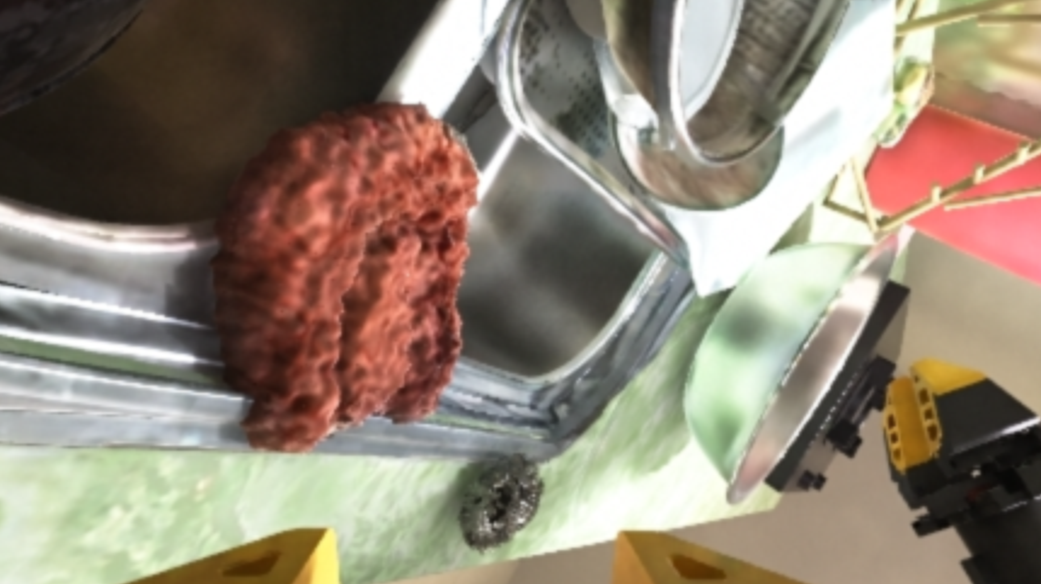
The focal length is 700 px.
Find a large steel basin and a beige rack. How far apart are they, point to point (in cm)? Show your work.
Large steel basin: at (754, 371), depth ≈ 52.7 cm
Beige rack: at (921, 23), depth ≈ 52.4 cm
Difference in the image plane ≈ 29.0 cm
Depth difference = 52.7 − 52.4 = 0.3 cm
Total distance = √(difference in the image plane² + depth difference²) = √(29.0² + 0.3²) = 29.0 cm
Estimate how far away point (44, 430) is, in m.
0.186
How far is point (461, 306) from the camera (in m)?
0.493
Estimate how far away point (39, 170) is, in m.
0.206
